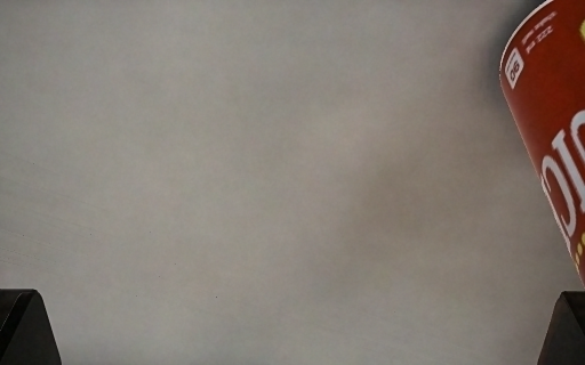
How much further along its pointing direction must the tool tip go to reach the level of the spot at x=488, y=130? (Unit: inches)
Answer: 5 in.
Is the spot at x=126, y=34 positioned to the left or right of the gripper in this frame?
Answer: Left.
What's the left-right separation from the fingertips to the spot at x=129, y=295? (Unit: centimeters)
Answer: 8 cm left.
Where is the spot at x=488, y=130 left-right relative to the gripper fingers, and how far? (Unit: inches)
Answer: 3 in right.
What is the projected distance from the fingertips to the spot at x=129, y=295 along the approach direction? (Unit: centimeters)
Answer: 14 cm.
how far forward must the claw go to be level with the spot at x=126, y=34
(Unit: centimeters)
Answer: 11 cm.
